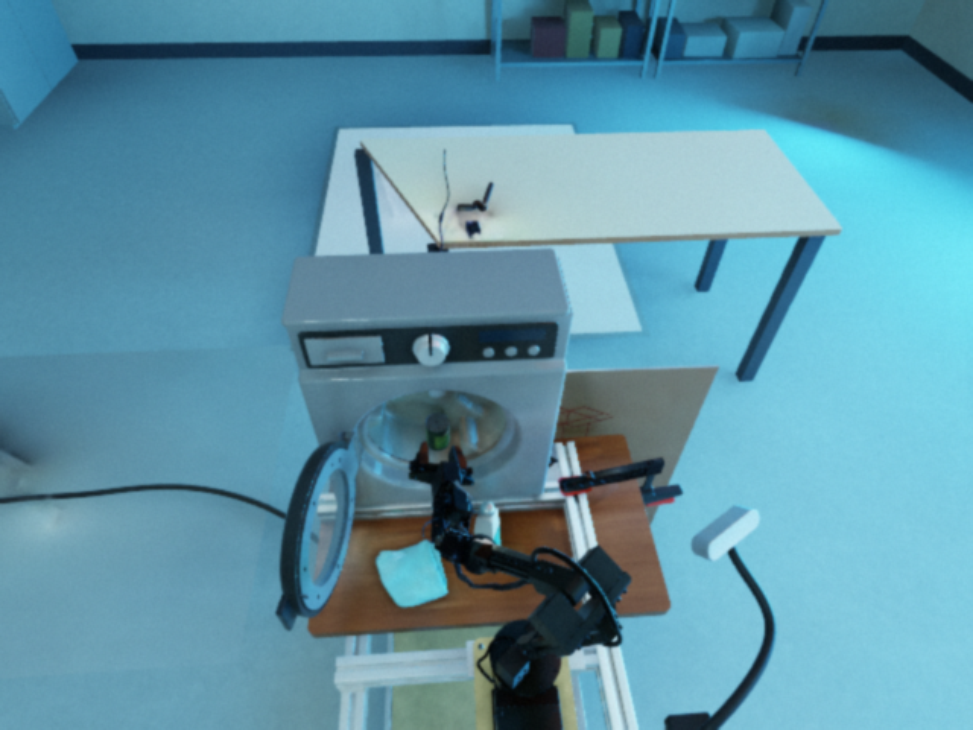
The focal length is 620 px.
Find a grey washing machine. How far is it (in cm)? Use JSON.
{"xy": [484, 298], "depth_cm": 84.2}
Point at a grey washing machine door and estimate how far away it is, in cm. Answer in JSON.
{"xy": [327, 481], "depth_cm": 88.7}
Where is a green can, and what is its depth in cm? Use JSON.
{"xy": [438, 443], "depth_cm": 111.2}
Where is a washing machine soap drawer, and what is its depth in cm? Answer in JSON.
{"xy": [354, 353], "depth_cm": 83.9}
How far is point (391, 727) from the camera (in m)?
1.453
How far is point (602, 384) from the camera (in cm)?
122.7
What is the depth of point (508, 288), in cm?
85.8
